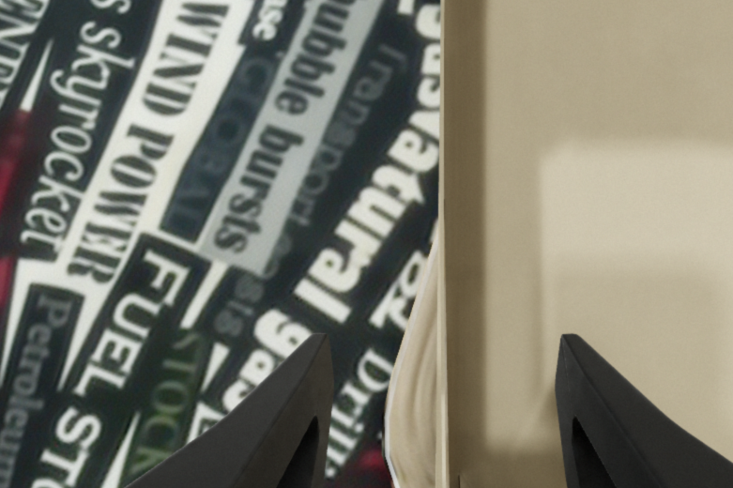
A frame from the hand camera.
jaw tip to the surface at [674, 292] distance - 8.4 cm.
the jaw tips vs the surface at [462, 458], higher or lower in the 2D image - Higher.
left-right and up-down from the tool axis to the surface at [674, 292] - 6.4 cm right; 2.2 cm down.
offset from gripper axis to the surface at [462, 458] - 0.6 cm right; 6.0 cm down.
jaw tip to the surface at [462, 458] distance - 6.4 cm.
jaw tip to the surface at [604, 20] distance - 10.8 cm.
